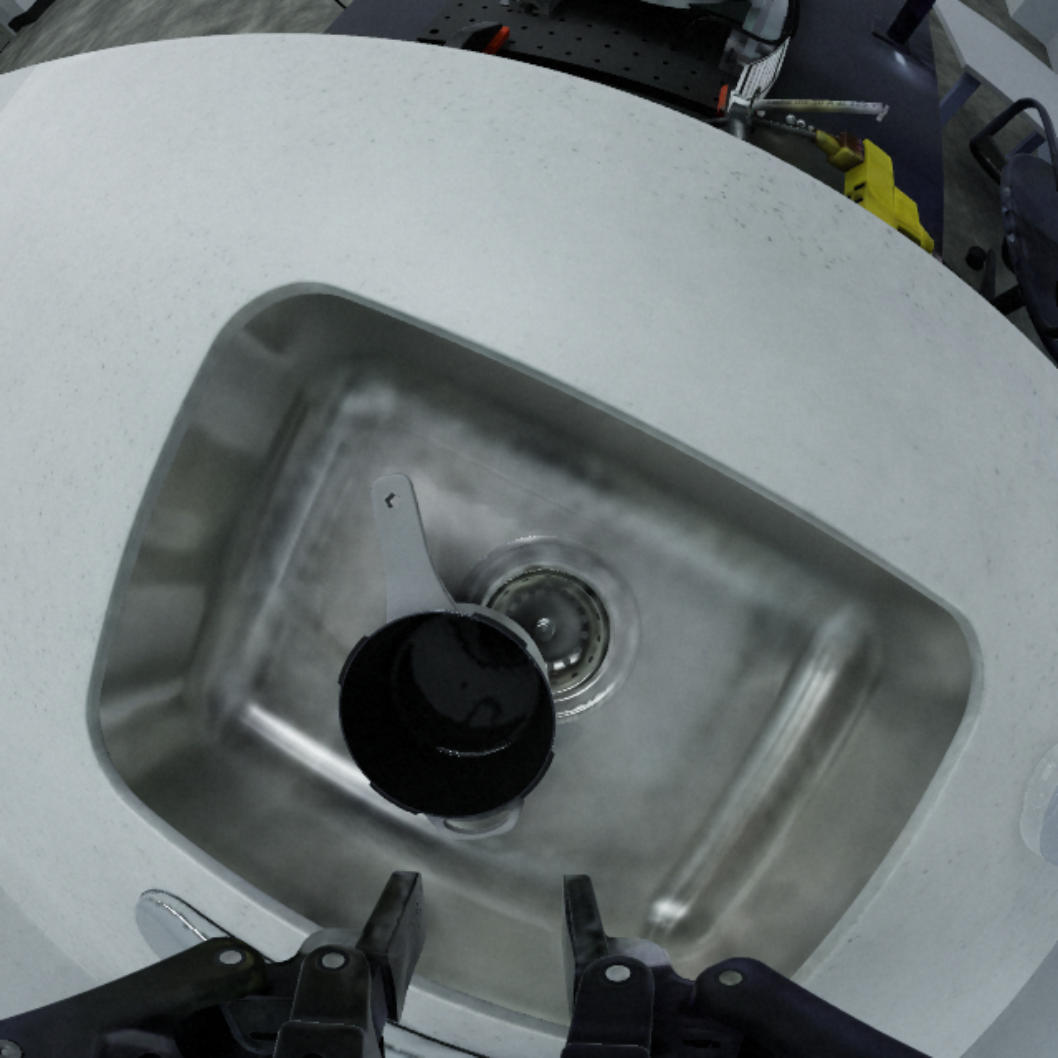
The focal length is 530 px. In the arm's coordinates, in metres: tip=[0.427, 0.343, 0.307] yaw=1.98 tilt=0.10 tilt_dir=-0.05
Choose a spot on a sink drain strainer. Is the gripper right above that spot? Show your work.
Sink drain strainer: at (538, 615)
Spot straight below the gripper: (529, 687)
Error right in the picture ≈ 0.005 m
Error up in the picture ≈ 0.042 m
Picture right, in the arm's axes = (cos(yaw), sin(yaw)) = (cos(1.98), sin(1.98)) = (-0.398, 0.917)
Picture up, in the arm's axes = (-sin(yaw), cos(yaw)) = (-0.917, -0.398)
Move = error right × picture right + error up × picture up = 0.005 × (-0.398, 0.917) + 0.042 × (-0.917, -0.398) = (-0.041, -0.012) m
Goal = tip + move = (0.427, 0.343) + (-0.041, -0.012) = (0.386, 0.331) m
Distance to move = √((-0.041)² + (-0.012)²) = 0.043 m
Lined up (within 0.02 m)? 0.043 ≥ 0.02, so no
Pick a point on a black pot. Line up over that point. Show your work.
Black pot: at (458, 733)
Spot straight below the gripper: (529, 687)
Error right in the picture ≈ -0.045 m
Error up in the picture ≈ -0.032 m
Picture right, in the arm's axes = (cos(yaw), sin(yaw)) = (cos(1.98), sin(1.98)) = (-0.398, 0.917)
Picture up, in the arm's axes = (-sin(yaw), cos(yaw)) = (-0.917, -0.398)
Move = error right × picture right + error up × picture up = -0.045 × (-0.398, 0.917) + (-0.032) × (-0.917, -0.398) = (0.047, -0.029) m
Goal = tip + move = (0.427, 0.343) + (0.047, -0.029) = (0.474, 0.314) m
Distance to move = √(0.047² + (-0.029)²) = 0.055 m
Lined up to begin with (within 0.02 m)? 0.055 ≥ 0.02, so no
